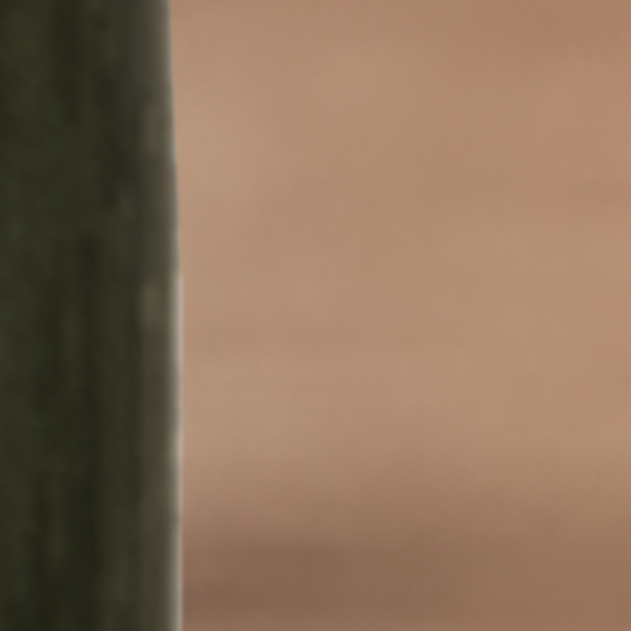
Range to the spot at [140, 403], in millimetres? Depth: 254 mm.
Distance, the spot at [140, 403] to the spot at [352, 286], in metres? Roughly 0.356 m.
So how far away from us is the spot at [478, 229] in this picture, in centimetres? 58.7 cm from the camera.
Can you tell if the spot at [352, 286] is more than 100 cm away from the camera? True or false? False
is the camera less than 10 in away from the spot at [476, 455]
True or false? False
